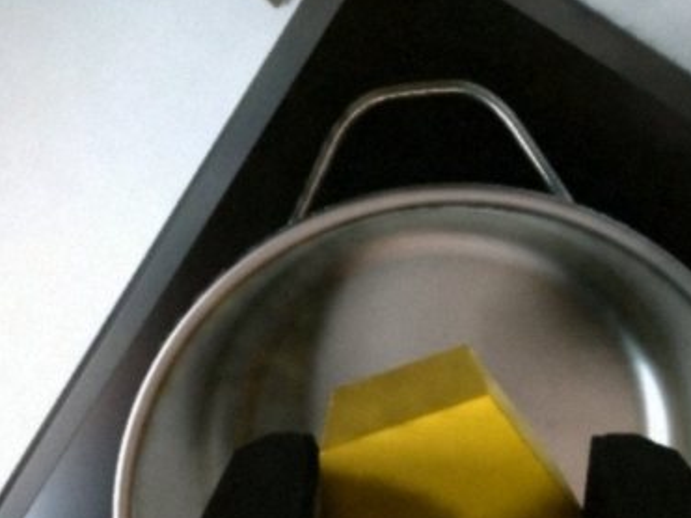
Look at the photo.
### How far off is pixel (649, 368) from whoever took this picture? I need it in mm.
226 mm

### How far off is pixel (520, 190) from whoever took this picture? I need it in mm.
175 mm

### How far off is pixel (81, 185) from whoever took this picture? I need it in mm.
236 mm

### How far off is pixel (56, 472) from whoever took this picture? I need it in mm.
239 mm

